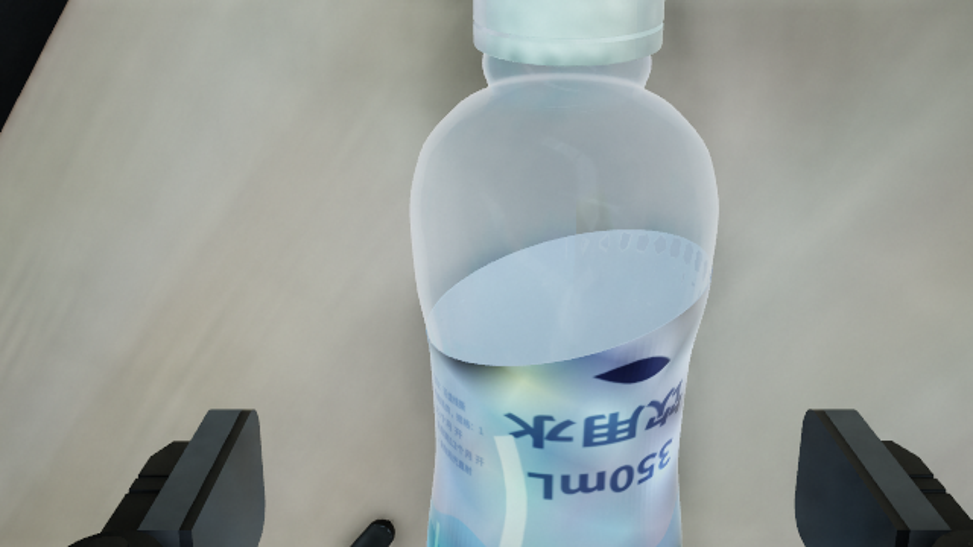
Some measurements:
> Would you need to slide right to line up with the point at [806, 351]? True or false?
true
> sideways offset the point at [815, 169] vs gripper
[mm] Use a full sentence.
The lateral offset of the point at [815, 169] from the gripper fingertips is 59 mm to the right.
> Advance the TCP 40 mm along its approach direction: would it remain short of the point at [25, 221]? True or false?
true
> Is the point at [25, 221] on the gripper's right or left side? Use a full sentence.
Relative to the end effector, the point at [25, 221] falls on the left.
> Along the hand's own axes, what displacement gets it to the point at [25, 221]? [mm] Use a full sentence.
The hand-frame displacement from the fingertips to the point at [25, 221] is 118 mm to the left, 15 mm up and 85 mm forward.
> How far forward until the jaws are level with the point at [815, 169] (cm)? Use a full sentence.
Along the tool axis, the point at [815, 169] sits beyond the tool tip by 4.9 cm.
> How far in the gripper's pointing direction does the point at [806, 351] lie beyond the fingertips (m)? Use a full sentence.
For the fingertips to be even with the point at [806, 351], the arm must advance 0.054 m.
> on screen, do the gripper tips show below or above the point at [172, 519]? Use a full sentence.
In the shot, the gripper tips are above the point at [172, 519].
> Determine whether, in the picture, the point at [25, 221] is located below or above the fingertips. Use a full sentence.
In the picture, the point at [25, 221] is above the fingertips.
